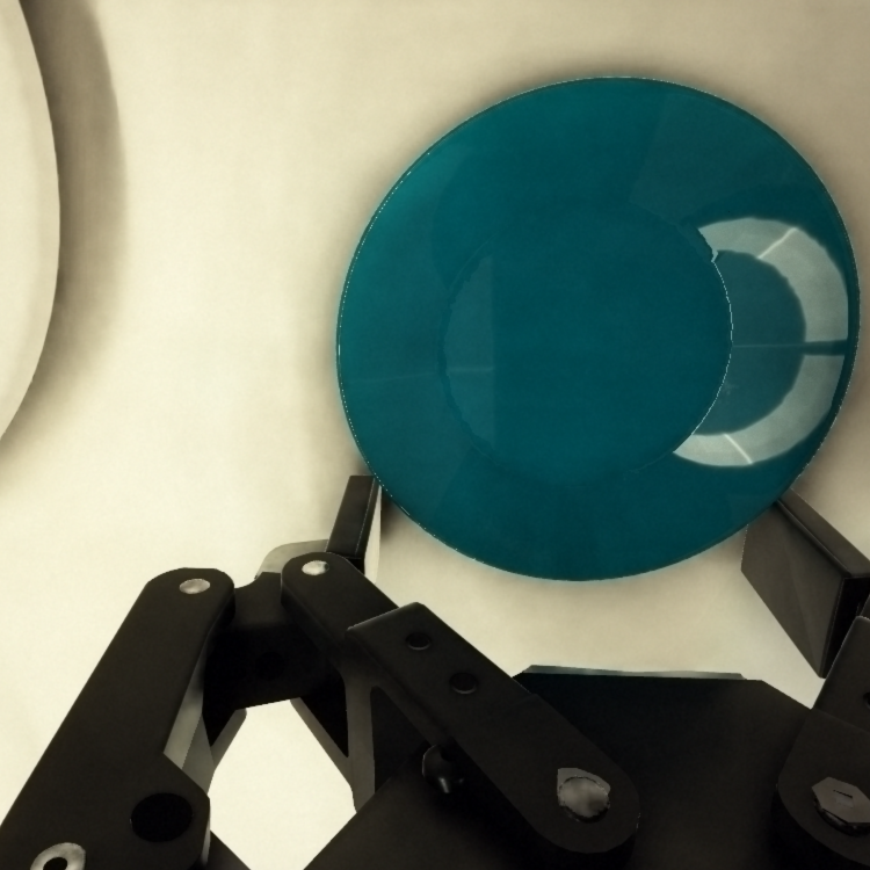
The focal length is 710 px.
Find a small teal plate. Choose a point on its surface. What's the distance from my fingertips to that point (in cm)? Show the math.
Where the fingertips would meet: pixel (558, 491), depth: about 16.8 cm
Small teal plate: pixel (679, 312), depth: about 14.0 cm
Forward = object depth - fingertip depth = 14.0 - 16.8 = -2.8 cm
Right of the fingertips: about 1.8 cm
Down from the fingertips: about -3.7 cm
Distance = sqrt(forward^2 + right^2 + down^2) = sqrt((-2.8)^2 + 1.8^2 + (-3.7)^2) = 5.0 cm
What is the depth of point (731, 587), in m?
0.165
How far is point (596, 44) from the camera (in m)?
0.127
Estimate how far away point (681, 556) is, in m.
0.149
